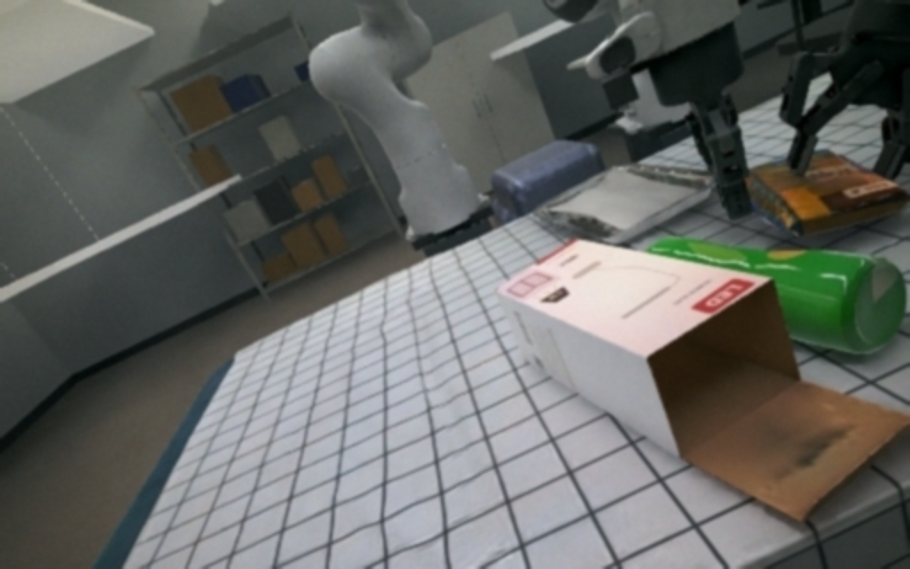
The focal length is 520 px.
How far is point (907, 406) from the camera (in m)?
0.30
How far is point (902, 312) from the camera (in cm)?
34.0
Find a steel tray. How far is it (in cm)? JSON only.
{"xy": [605, 230], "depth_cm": 70.1}
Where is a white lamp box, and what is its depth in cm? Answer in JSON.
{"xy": [710, 360], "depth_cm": 39.7}
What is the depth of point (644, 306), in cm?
34.6
